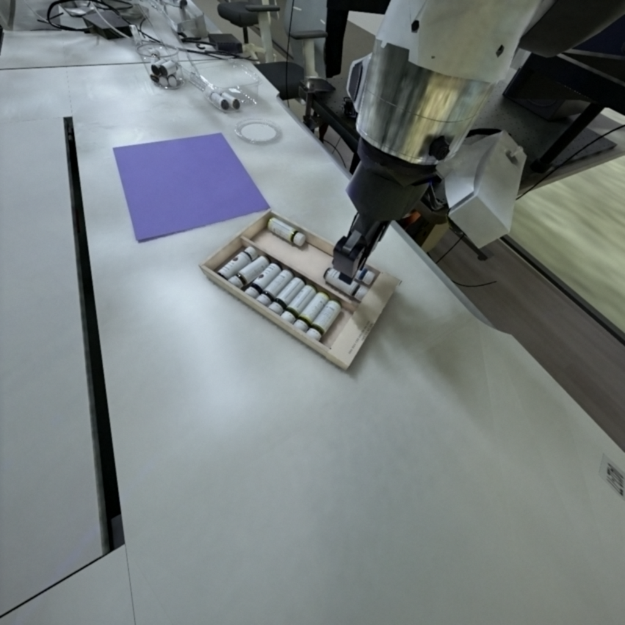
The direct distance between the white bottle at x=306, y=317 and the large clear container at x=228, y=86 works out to 34.6 inches.
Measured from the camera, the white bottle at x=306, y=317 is 13.4 inches away.
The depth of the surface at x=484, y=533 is 10.3 inches.
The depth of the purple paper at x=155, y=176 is 19.8 inches.
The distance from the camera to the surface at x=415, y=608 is 9.0 inches.
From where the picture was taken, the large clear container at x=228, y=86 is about 29.1 inches away.
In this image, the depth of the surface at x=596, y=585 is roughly 9.8 inches.
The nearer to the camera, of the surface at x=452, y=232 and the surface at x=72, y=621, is the surface at x=72, y=621.
